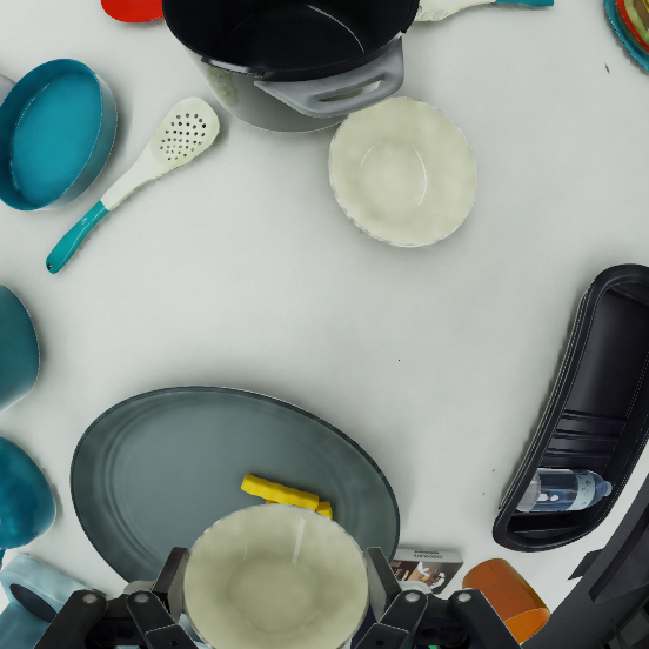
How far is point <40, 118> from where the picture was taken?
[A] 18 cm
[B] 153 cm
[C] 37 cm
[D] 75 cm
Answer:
A
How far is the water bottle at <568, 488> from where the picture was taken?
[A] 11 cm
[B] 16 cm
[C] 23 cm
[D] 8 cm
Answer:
C
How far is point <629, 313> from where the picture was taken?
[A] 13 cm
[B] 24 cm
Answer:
B
